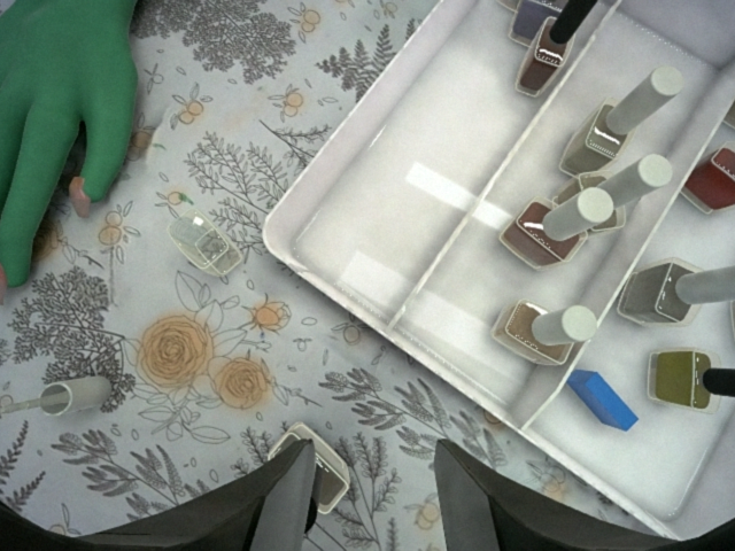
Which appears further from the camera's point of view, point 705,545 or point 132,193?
point 132,193

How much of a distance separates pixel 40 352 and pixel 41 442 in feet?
0.15

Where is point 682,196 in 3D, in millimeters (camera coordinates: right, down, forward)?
(190, -47, 227)

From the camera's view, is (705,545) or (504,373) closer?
(705,545)

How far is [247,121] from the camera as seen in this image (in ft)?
0.78

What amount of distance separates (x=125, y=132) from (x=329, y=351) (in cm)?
17.1

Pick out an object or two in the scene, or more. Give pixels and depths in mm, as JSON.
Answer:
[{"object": "grey nail polish bottle", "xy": [647, 299], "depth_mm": 191}, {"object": "yellow nail polish bottle", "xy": [664, 377], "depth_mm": 195}, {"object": "small clear bottle", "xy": [204, 234], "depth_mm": 188}]

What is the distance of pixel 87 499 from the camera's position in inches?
7.86

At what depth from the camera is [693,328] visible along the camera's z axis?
8.42 inches

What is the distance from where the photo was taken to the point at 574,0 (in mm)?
180

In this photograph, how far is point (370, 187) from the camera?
22.7 cm

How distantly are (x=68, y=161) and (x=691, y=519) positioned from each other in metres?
0.39

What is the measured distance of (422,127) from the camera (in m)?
0.23

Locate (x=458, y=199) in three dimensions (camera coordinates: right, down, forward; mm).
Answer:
(54, -45, 226)

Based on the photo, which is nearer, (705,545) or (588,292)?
(705,545)

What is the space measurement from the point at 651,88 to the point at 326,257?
171 millimetres

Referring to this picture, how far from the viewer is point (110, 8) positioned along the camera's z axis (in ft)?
0.72

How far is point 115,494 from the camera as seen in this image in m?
0.20
